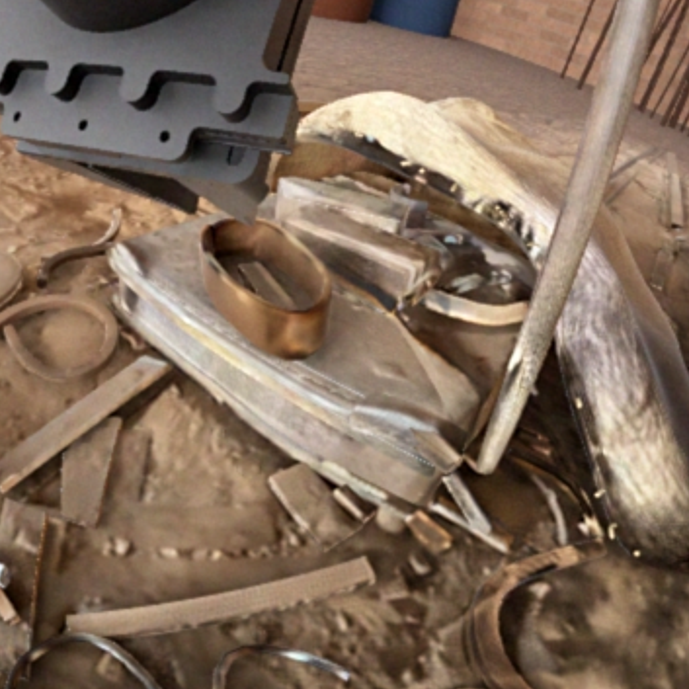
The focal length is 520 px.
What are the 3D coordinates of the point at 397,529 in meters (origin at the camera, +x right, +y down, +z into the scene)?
(0.025, 0.101, 0.270)

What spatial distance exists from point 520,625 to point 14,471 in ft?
0.874

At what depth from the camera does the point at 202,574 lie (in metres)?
0.234

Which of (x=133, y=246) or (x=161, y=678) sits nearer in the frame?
(x=161, y=678)

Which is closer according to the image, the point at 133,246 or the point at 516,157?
the point at 133,246

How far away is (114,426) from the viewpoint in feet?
0.937

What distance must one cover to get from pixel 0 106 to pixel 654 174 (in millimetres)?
1251

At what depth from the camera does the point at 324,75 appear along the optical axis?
1.146 m

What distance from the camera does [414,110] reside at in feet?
1.166

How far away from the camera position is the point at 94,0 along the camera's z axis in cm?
6.9

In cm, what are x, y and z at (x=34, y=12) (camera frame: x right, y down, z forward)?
(-7.3, -6.5, 8.3)

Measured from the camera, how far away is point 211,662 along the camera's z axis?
0.201 m

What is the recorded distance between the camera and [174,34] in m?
0.080

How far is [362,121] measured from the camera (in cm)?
37.1

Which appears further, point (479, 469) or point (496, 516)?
point (479, 469)

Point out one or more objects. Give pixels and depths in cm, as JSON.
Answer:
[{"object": "long pale pole", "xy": [600, 145], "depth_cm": 17.6}, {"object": "curved brown strip", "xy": [502, 680], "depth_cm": 19.7}, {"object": "oval brown metal ring", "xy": [291, 256], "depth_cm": 32.0}, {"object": "flat brown strip", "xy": [205, 609], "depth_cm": 21.7}]

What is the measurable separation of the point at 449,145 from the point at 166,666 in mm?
358

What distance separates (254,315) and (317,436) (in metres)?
0.079
